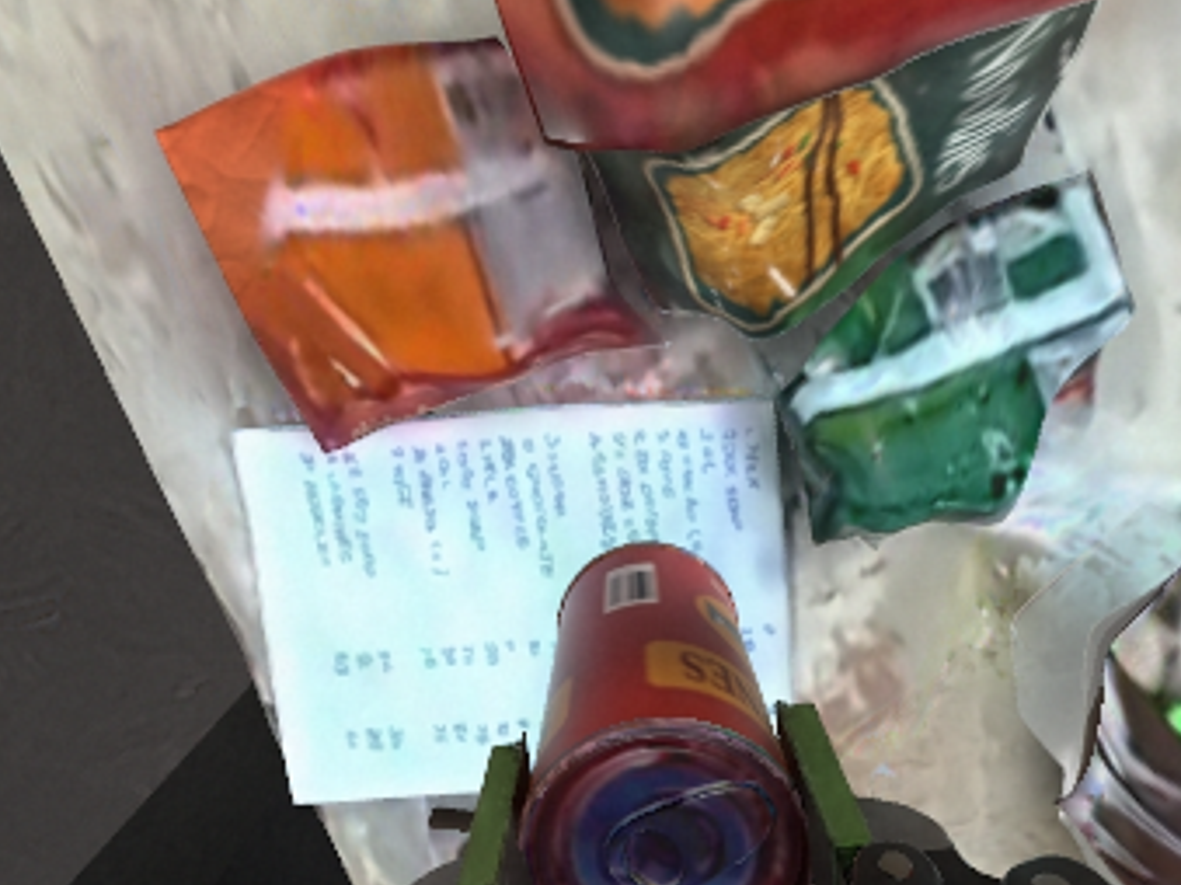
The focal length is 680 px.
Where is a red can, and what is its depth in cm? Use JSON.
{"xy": [653, 670], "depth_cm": 13.7}
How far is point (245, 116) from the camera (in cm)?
21.8
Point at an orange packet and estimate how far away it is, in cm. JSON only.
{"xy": [426, 189], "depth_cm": 22.0}
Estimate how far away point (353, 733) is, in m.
0.271
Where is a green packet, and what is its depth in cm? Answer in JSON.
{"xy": [935, 343], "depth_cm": 22.1}
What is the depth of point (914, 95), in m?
0.177
